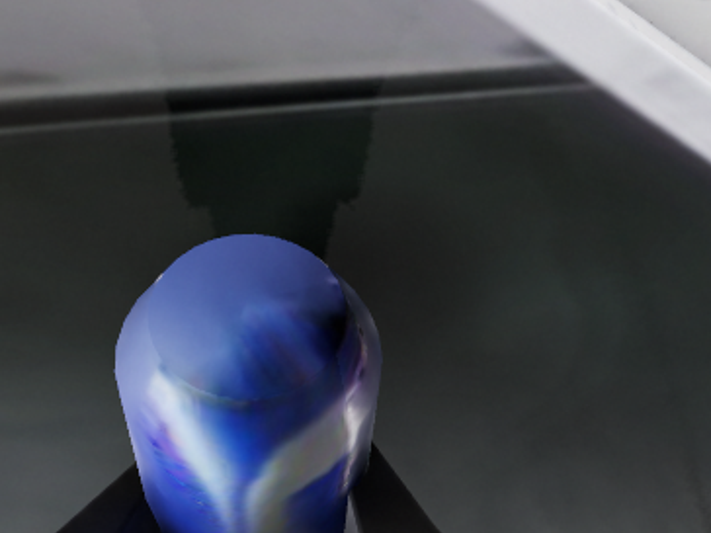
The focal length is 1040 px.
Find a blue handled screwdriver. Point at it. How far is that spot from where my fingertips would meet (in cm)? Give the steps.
Where the fingertips would meet: pixel (254, 486), depth ≈ 13.1 cm
Blue handled screwdriver: pixel (284, 405), depth ≈ 9.0 cm
Forward = object depth − fingertip depth = 9.0 − 13.1 = -4.1 cm
Right of the fingertips ≈ 0.5 cm
Down from the fingertips ≈ -1.9 cm
Straight-line distance = √(forward² + right² + down²) = √((-4.1)² + 0.5² + (-1.9)²) = 4.5 cm
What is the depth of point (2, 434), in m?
0.17
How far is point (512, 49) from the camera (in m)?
0.12
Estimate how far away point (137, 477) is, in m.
0.12
